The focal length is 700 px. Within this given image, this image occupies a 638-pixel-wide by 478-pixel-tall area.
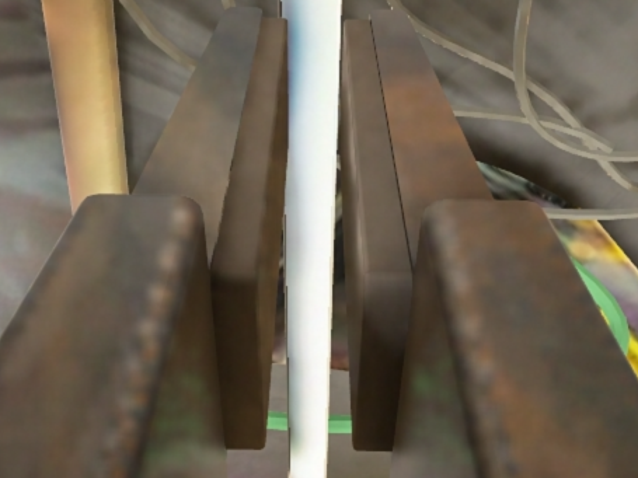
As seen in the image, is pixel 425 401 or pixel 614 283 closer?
pixel 425 401

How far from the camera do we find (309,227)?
0.105 m

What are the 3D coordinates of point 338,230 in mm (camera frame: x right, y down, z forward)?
(5, -2, 178)

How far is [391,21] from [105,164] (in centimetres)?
11.3

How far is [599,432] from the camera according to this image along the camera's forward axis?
0.090 feet

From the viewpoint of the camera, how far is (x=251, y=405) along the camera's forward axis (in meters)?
0.051

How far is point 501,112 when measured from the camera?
161mm

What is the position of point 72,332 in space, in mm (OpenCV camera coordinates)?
(-11, 4, 31)

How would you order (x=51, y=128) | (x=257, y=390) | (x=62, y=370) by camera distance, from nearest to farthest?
(x=62, y=370) < (x=257, y=390) < (x=51, y=128)

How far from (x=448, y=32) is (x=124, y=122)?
3.38 inches

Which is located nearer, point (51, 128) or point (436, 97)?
point (436, 97)

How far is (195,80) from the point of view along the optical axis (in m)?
0.066

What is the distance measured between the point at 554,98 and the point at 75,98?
0.109 meters

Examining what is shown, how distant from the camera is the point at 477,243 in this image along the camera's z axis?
0.037 meters

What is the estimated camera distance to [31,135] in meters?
0.186

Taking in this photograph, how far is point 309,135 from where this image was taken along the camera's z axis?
9.5 centimetres

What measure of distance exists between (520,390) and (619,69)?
0.540 feet
